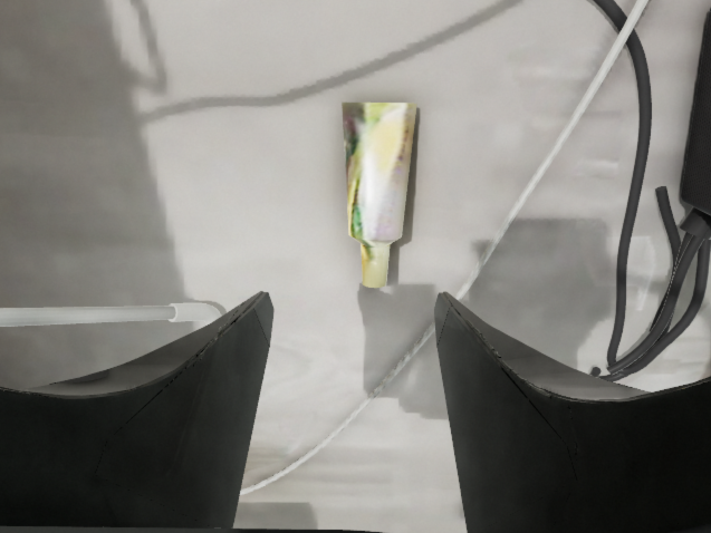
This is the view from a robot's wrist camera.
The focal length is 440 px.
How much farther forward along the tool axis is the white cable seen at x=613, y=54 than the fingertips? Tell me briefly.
Roughly 9.3 centimeters ahead of the tips.
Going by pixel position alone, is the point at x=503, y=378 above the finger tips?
No.
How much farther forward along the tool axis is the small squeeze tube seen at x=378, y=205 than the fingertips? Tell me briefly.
Roughly 5.8 centimeters ahead of the tips.
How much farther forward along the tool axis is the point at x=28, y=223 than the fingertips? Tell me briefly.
Roughly 7.4 centimeters ahead of the tips.
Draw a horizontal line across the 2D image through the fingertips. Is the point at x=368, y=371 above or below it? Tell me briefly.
In the 2D image, the point at x=368, y=371 is below the fingertips.
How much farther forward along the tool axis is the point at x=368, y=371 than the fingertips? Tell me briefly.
Roughly 2.9 centimeters ahead of the tips.
